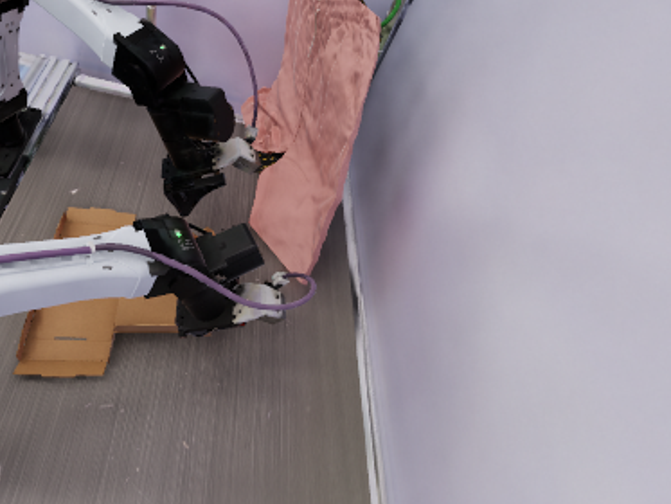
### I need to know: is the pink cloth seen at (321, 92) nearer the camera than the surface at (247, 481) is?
Nope

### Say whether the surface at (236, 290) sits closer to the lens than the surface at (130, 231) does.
Nope

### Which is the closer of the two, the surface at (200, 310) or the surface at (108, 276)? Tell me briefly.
Should be the surface at (108, 276).

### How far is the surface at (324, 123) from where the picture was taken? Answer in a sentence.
It's 70.3 cm away.

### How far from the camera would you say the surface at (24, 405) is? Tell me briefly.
53.4 cm from the camera.

